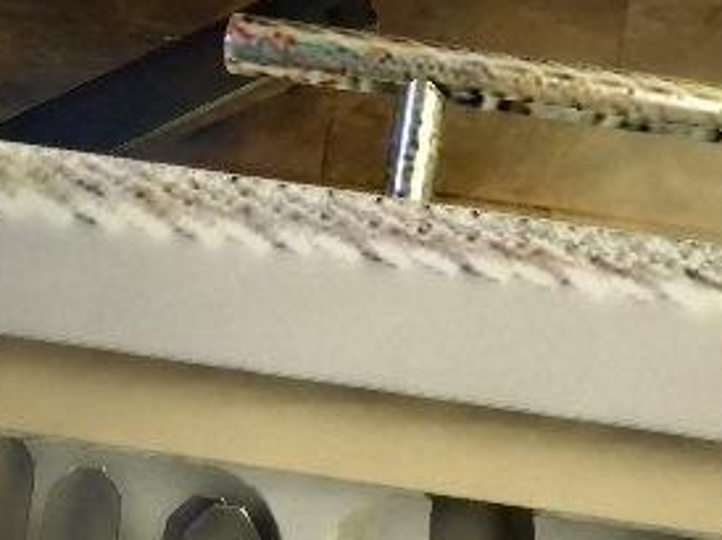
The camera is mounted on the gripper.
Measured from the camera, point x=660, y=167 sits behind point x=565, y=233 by 82.4 cm.
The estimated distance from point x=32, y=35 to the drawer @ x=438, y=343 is 101.0 cm.
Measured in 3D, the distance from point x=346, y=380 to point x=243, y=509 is 11.0 cm.
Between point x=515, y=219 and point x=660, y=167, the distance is 89.5 cm.
